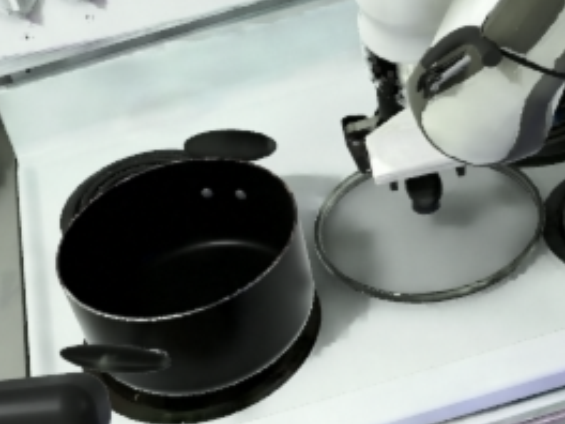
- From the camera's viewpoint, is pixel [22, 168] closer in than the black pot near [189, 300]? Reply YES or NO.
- NO
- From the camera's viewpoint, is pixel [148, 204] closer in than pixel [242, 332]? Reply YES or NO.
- NO
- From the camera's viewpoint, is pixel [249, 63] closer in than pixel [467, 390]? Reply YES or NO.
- NO
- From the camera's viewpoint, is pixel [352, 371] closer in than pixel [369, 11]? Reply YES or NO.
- NO
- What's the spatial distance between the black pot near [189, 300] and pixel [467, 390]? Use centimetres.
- about 29.1 centimeters
